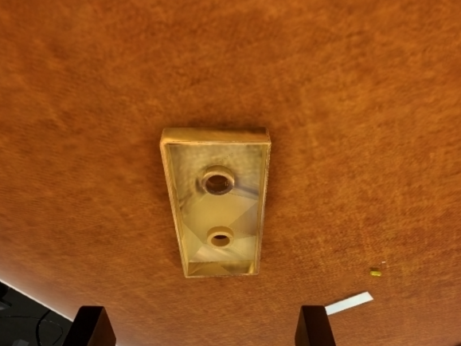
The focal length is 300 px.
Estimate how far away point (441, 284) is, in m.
0.20
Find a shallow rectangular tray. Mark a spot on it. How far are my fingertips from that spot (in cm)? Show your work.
Where the fingertips would meet: pixel (207, 309), depth ≈ 10.5 cm
Shallow rectangular tray: pixel (236, 160), depth ≈ 12.5 cm
Ahead = object depth − fingertip depth = 12.5 − 10.5 = 2.0 cm
Right of the fingertips ≈ 1.0 cm
Down from the fingertips ≈ -5.2 cm
Straight-line distance = √(ahead² + right² + down²) = √(2.0² + 1.0² + (-5.2)²) = 5.7 cm
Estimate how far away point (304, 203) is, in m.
0.15
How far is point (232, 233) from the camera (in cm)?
15.2
